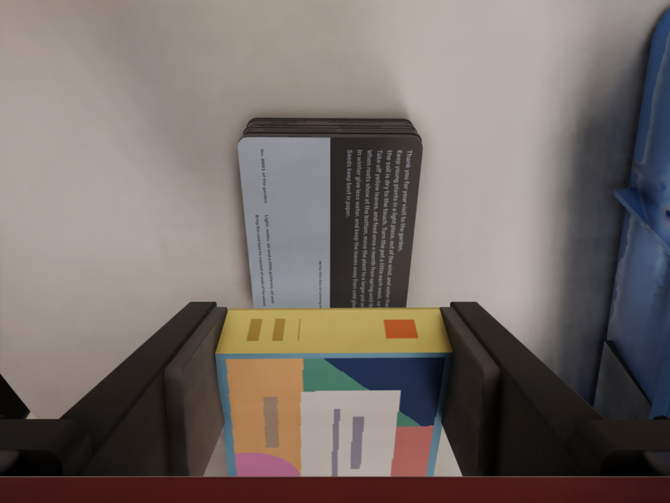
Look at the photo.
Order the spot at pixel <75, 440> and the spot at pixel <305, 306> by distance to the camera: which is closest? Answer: Going with the spot at pixel <75, 440>.
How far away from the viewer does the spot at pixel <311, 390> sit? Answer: About 0.109 m.
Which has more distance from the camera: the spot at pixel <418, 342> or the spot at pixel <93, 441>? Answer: The spot at pixel <418, 342> is further away.
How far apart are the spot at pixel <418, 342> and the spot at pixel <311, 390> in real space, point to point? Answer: It's about 0.027 m.
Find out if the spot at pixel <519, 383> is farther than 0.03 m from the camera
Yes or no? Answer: Yes
